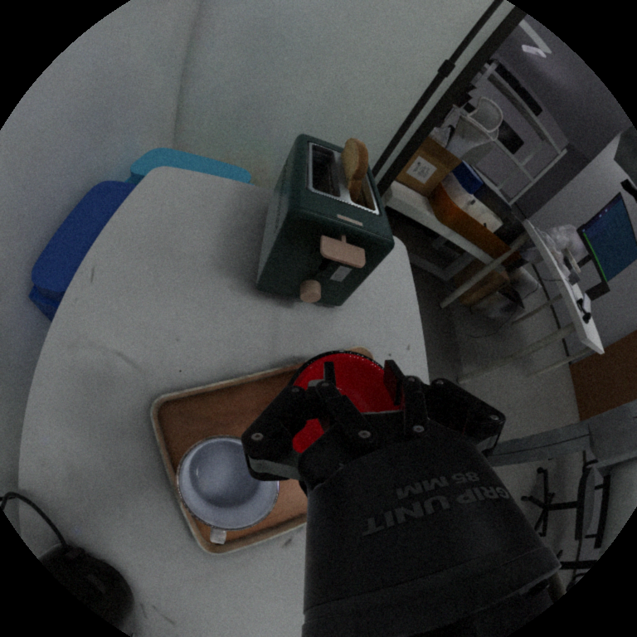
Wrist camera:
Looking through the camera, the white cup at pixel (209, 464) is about 230 millimeters away.
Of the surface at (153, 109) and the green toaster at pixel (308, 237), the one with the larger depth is the surface at (153, 109).
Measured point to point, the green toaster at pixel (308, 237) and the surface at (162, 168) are 410 millimeters apart.
